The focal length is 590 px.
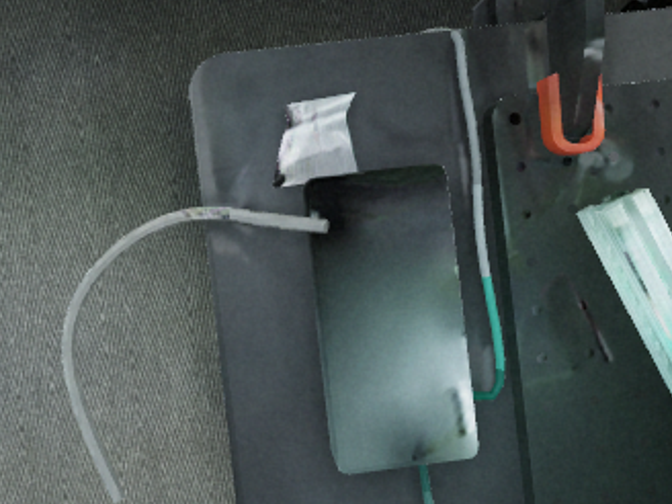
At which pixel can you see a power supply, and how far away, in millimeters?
(355, 283), 297 millimeters

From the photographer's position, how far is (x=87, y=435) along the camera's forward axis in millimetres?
298

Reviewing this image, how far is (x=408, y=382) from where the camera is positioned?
30.4 cm

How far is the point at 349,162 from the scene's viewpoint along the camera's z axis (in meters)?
0.32

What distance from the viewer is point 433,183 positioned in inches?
11.87

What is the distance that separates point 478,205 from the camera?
0.33 meters

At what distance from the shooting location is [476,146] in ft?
1.07

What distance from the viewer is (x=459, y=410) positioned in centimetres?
30.9

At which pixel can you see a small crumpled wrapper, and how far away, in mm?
(320,126), 309 mm

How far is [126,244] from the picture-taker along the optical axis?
0.975 feet
